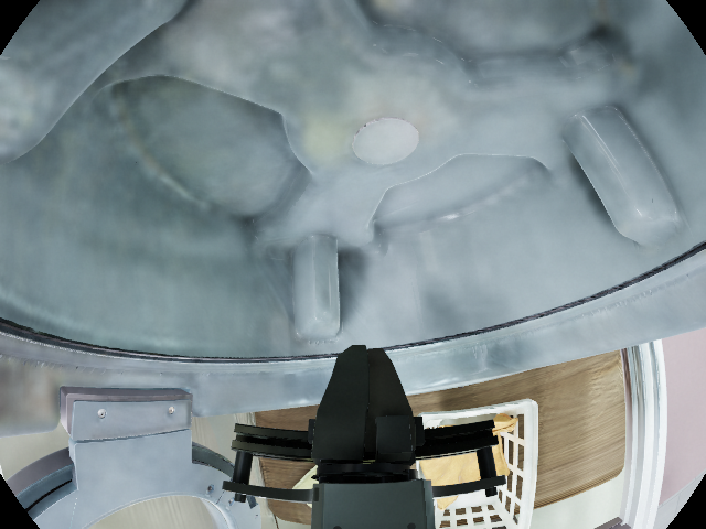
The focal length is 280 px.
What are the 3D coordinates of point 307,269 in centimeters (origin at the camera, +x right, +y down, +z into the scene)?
(-2.8, 0.3, 16.8)

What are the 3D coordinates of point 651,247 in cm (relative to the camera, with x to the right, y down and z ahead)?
(13.1, -0.8, 7.4)

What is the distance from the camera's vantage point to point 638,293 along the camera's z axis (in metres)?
0.088

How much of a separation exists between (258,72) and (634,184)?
138 millimetres

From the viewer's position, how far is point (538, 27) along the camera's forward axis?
61 millimetres

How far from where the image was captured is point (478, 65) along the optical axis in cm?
7.9

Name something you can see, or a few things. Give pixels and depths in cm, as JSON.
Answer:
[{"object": "washing machine", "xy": [75, 376], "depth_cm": 6.4}]

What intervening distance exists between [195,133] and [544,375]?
1.107 ft

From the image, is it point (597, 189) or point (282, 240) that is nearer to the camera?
point (597, 189)

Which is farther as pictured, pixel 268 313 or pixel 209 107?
pixel 268 313

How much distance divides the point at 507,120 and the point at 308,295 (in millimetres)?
138

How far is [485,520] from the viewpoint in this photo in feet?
0.563

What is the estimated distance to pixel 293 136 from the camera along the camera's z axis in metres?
0.095

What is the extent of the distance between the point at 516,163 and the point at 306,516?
40.4cm

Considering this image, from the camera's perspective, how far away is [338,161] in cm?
11.0

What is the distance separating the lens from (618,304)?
103mm

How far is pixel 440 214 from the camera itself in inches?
7.69

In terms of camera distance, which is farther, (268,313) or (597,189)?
(268,313)
